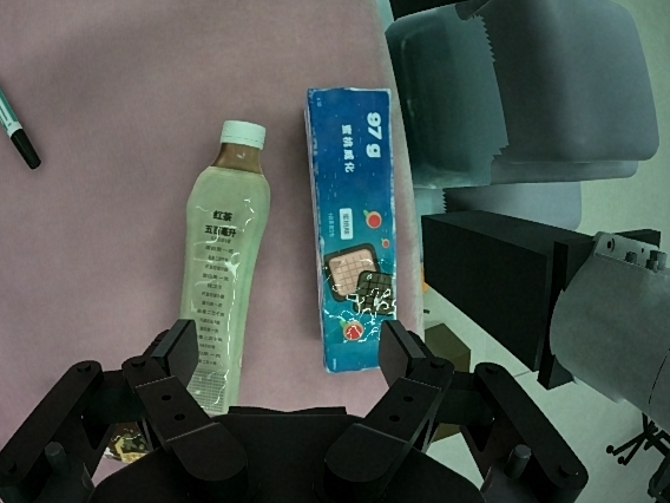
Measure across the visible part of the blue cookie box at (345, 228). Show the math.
Physical size ≈ 5.7 cm
Endpoints: (315, 230), (395, 227)
Apparent size = sqrt((395 - 315)^2 + (230 - 227)^2) = 80 px
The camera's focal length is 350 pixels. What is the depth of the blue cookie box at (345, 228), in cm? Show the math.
Distance = focal length * physical size / apparent size = 350 * 5.7 / 80 = 24.9 cm
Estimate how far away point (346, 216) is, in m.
0.23
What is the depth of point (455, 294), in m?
0.54
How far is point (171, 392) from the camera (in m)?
0.08
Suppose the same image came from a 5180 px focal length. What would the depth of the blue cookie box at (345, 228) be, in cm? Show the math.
Distance = focal length * physical size / apparent size = 5180 * 5.7 / 80 = 369.1 cm
